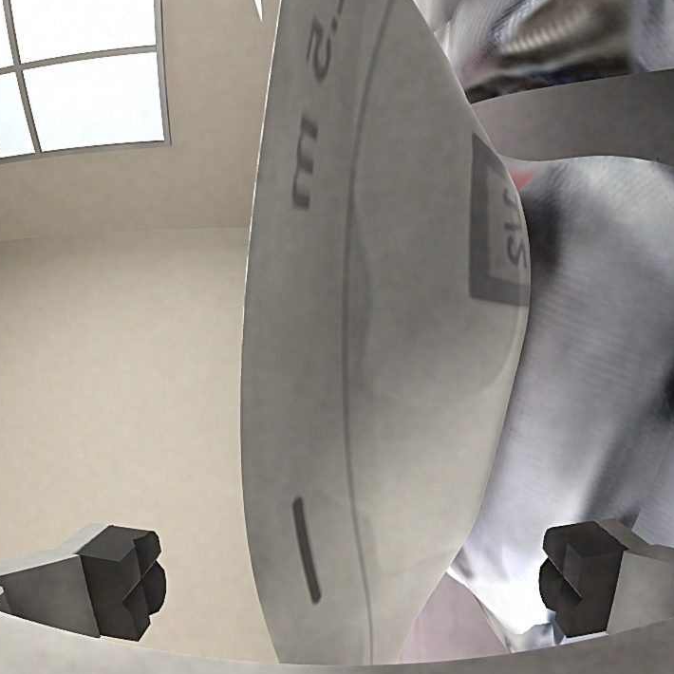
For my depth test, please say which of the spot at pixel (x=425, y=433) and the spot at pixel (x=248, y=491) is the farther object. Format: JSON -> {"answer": "spot at pixel (x=425, y=433)"}
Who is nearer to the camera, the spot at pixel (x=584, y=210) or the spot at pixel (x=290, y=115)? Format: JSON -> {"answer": "spot at pixel (x=290, y=115)"}
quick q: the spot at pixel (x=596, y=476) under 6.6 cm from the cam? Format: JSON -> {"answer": false}
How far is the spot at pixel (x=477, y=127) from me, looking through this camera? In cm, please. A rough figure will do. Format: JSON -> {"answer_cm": 8}
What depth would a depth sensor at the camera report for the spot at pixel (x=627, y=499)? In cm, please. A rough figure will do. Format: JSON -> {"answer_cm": 9}
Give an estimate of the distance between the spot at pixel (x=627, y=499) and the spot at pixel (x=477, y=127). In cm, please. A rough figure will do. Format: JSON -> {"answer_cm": 8}
